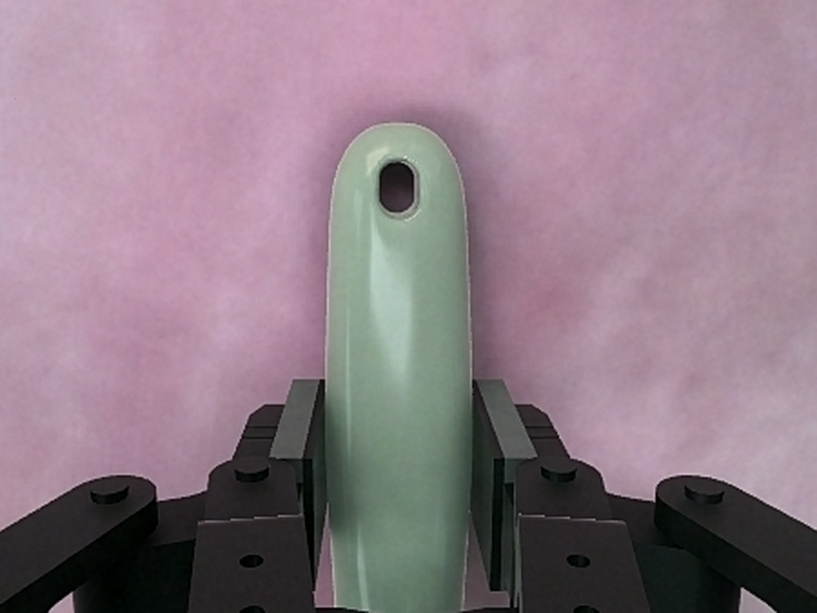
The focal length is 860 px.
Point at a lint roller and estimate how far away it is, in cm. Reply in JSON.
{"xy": [420, 465], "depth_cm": 14.3}
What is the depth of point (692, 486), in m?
0.113
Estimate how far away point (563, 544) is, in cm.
9.2
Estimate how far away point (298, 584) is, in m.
0.085
